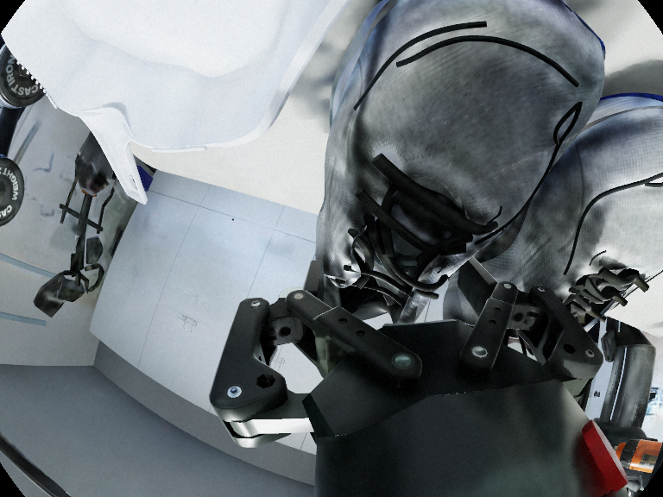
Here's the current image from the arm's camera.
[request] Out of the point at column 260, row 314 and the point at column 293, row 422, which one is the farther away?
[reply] point at column 260, row 314
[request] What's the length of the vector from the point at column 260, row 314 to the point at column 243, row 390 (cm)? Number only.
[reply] 3.9
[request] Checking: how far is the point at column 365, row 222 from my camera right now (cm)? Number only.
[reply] 11.3
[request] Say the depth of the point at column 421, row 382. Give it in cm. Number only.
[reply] 7.2
